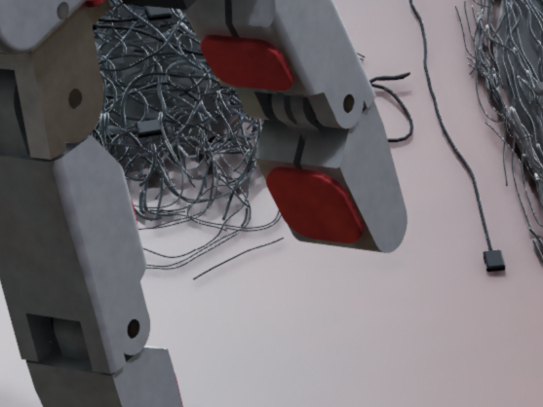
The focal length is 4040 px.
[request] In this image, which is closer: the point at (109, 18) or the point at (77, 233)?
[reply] the point at (77, 233)
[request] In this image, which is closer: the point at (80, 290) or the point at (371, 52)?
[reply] the point at (80, 290)
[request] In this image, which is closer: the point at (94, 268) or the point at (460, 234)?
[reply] the point at (94, 268)
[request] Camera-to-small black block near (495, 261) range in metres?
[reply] roughly 1.46 meters
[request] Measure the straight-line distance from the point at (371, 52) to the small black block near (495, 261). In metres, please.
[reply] roughly 0.12 meters
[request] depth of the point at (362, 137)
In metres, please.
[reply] roughly 1.29 meters
